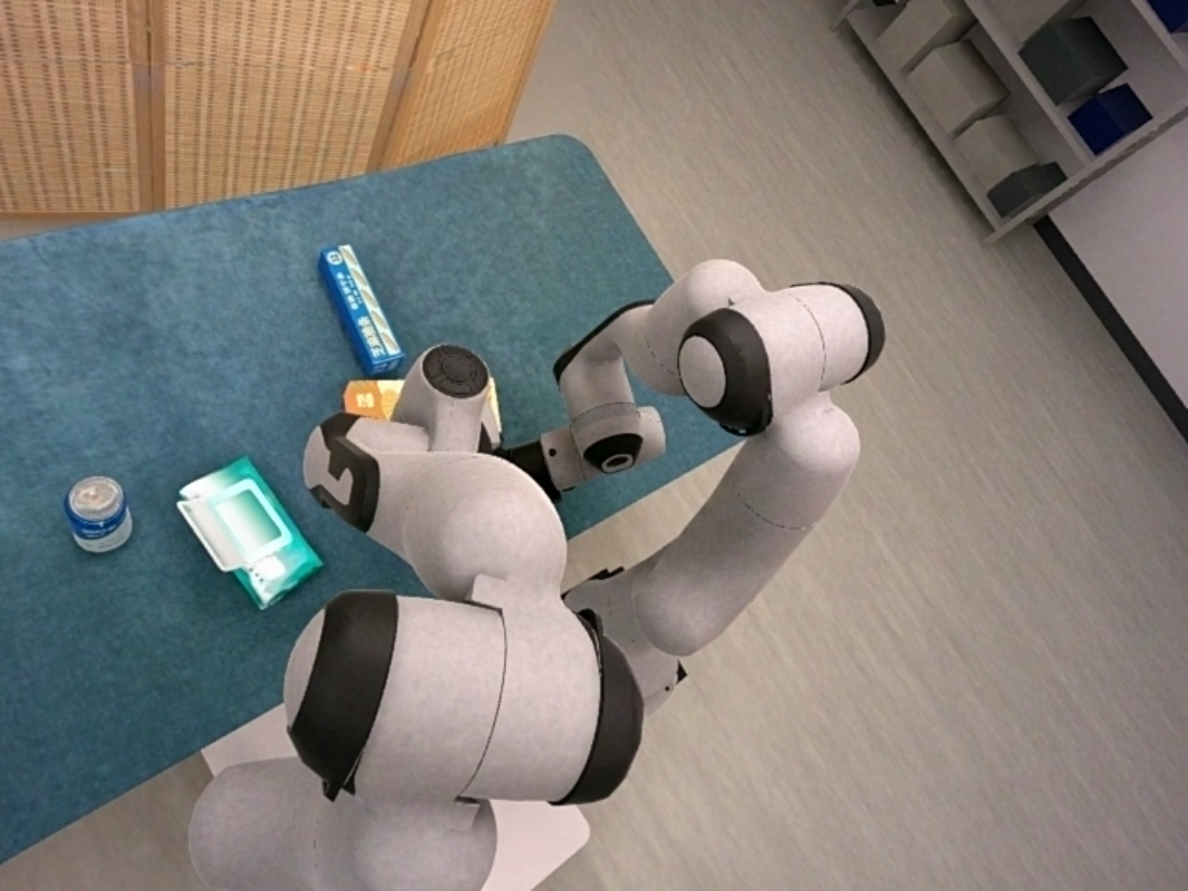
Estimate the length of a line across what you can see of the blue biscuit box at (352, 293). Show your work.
Actual span ≈ 21.3 cm
Endpoints: (331, 249), (389, 370)
Apparent span = √((389 - 331)² + (370 - 249)²) = 134 px
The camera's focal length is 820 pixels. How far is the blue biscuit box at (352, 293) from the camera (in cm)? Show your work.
Depth = focal length × actual span / apparent span = 820 × 21.3 / 134 = 130.3 cm
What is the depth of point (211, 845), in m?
0.655
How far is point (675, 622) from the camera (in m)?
0.917
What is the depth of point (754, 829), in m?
2.088
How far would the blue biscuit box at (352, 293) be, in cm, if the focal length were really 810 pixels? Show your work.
Depth = focal length × actual span / apparent span = 810 × 21.3 / 134 = 128.8 cm
